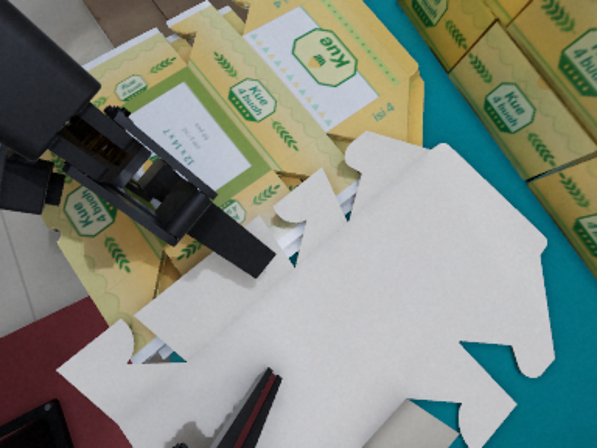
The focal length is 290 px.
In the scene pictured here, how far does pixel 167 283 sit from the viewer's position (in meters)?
0.240

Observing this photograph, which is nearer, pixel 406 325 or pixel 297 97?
pixel 406 325

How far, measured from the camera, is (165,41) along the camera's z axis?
288 millimetres

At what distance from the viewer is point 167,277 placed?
24.1 cm

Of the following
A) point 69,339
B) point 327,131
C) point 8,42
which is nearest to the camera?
point 8,42

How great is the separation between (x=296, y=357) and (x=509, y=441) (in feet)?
0.620

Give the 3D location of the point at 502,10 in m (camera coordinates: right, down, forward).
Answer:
(0.178, -0.189, 0.277)

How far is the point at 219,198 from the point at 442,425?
23.6cm

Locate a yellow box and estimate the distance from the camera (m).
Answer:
(512, 100), 0.301 m

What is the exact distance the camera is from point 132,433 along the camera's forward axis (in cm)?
21.1

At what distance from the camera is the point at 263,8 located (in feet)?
1.041

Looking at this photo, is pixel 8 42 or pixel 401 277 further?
pixel 401 277

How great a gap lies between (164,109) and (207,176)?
8.3 centimetres

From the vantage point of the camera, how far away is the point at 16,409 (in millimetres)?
437

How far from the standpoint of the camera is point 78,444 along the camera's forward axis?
44.3 cm

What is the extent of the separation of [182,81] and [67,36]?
0.676m

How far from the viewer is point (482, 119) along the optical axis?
0.333 meters

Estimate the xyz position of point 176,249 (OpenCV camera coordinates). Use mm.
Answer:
(-107, 22, 239)
